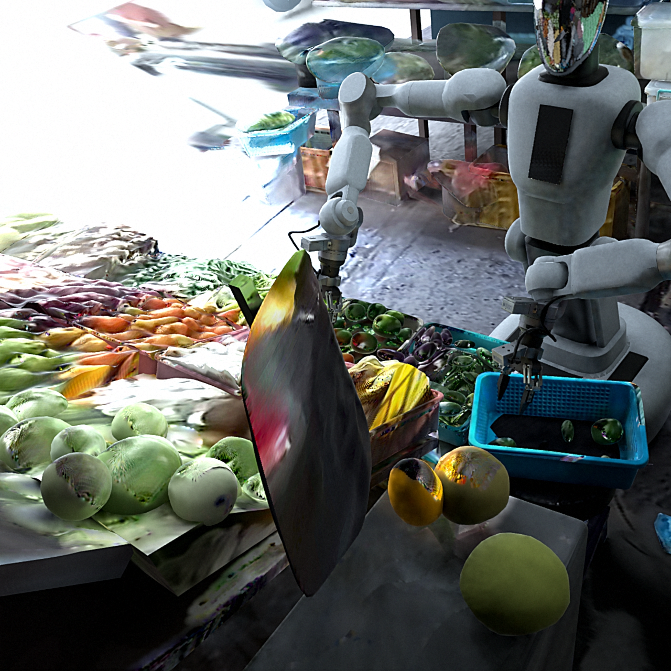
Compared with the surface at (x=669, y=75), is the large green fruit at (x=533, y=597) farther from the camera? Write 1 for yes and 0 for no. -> 0
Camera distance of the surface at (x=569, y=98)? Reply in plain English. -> The camera is 156 cm from the surface at (x=569, y=98).
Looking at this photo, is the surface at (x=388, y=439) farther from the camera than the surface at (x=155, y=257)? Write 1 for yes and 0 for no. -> 0
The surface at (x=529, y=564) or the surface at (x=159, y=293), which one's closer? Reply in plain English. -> The surface at (x=529, y=564), I think.
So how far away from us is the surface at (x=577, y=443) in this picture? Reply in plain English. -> 168 cm or so.
